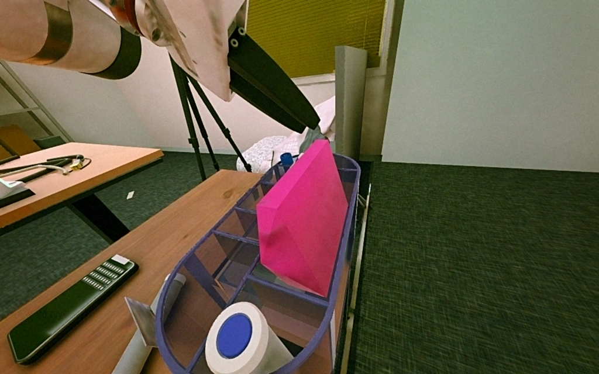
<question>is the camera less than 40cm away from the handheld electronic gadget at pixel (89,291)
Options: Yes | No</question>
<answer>Yes</answer>
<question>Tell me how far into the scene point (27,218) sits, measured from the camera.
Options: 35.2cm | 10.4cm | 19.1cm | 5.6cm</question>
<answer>35.2cm</answer>
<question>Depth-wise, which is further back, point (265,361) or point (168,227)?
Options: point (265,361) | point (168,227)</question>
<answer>point (168,227)</answer>
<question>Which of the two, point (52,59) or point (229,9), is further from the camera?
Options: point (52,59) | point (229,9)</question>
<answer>point (52,59)</answer>
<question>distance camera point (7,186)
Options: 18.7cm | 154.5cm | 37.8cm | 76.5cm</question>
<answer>37.8cm</answer>
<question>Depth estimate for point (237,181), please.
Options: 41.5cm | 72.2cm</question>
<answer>41.5cm</answer>
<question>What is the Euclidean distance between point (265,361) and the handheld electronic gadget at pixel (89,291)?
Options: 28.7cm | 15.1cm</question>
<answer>28.7cm</answer>
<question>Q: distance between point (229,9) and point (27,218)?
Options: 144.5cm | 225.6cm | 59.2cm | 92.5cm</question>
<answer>59.2cm</answer>
